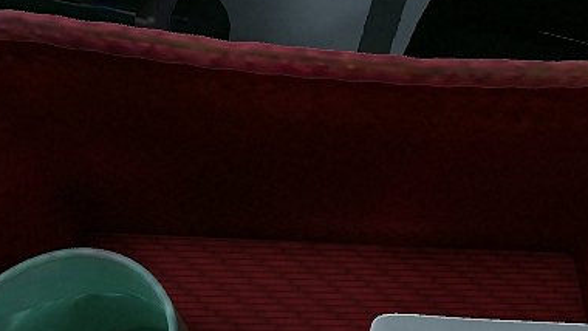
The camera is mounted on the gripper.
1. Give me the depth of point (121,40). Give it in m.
0.213 m
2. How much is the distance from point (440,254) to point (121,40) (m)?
0.233 m
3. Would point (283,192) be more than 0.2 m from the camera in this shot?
yep
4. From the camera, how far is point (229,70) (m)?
0.220 m
